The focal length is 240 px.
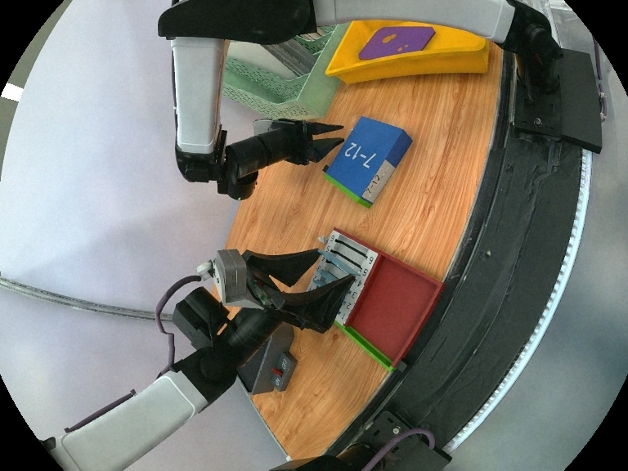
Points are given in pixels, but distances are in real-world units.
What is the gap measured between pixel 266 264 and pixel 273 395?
36.0cm

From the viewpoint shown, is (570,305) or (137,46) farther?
(137,46)

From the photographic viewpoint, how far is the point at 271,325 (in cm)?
28.6

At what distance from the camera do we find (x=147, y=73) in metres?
0.471

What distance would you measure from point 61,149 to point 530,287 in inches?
42.09

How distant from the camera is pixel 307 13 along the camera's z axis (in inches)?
4.93

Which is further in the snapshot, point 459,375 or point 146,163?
point 146,163

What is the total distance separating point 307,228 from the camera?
0.501 m

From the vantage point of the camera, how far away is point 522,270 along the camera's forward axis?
0.637 ft

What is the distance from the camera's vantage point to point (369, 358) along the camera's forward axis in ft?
1.064

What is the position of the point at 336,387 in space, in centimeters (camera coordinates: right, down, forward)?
(3.9, 26.3, 35.1)

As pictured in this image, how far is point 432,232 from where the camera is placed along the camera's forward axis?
30.0 centimetres

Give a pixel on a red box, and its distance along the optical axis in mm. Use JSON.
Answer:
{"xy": [386, 316], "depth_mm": 318}

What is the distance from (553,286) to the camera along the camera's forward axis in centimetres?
16.0

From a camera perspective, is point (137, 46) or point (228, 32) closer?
point (228, 32)

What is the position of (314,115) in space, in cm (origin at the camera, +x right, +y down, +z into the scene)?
(0.1, -30.8, 55.5)

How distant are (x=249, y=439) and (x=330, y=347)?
1.370ft

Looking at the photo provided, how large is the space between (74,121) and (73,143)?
6.8 cm
